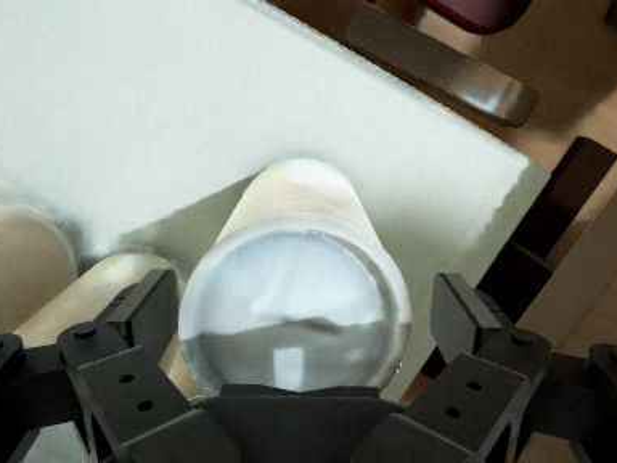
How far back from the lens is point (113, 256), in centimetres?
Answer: 23.5 centimetres.
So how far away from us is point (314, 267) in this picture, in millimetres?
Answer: 126 millimetres.
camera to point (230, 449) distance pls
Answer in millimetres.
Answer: 60 millimetres.
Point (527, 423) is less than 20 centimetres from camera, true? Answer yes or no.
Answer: Yes.
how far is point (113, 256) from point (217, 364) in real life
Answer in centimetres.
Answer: 12.9 centimetres.
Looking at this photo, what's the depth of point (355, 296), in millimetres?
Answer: 129 millimetres.
